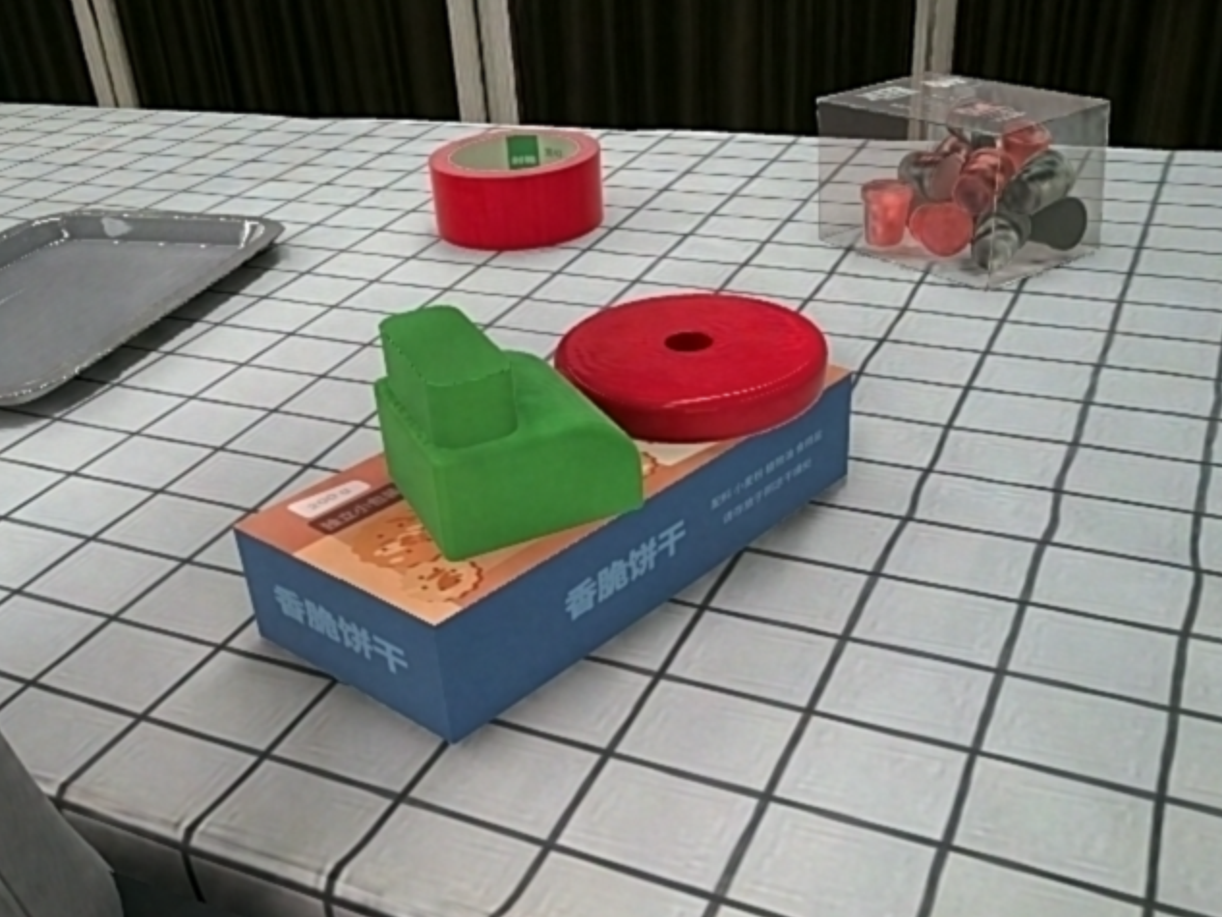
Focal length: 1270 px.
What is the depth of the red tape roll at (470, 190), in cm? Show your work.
Physical size ≈ 9.9 cm
Edges: (432, 195), (601, 184)
Size in the image = √((601 − 432)² + (195 − 184)²) = 169 px
Distance from the camera = focal length × physical size / size in the image = 1270 × 9.9 / 169 = 74.4 cm
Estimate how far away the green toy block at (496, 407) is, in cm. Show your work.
Physical size ≈ 6.7 cm
Edges: (472, 322), (535, 538)
Size in the image = √((535 − 472)² + (538 − 322)²) = 225 px
Distance from the camera = focal length × physical size / size in the image = 1270 × 6.7 / 225 = 37.8 cm
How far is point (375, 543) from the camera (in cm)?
38.5
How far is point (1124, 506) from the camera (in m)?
0.454
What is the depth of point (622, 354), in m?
0.447
